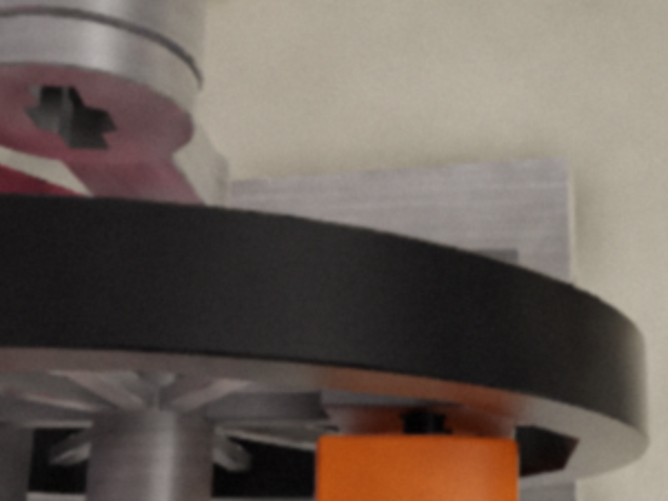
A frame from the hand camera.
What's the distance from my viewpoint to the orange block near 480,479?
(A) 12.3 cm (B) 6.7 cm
A
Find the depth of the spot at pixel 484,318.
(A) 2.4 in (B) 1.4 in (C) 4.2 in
C
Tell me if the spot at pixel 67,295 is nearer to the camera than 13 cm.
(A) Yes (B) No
A
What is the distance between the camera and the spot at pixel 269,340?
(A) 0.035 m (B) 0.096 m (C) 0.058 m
B
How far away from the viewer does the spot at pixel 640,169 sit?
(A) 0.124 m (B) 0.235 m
B
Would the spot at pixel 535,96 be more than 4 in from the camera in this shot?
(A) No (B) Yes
B
